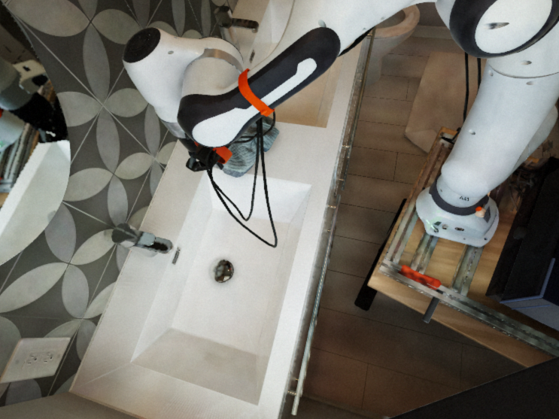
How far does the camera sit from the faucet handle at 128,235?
28.0 in.
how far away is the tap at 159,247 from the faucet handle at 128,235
2.9 in.
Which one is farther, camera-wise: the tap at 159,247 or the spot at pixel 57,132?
The tap at 159,247.
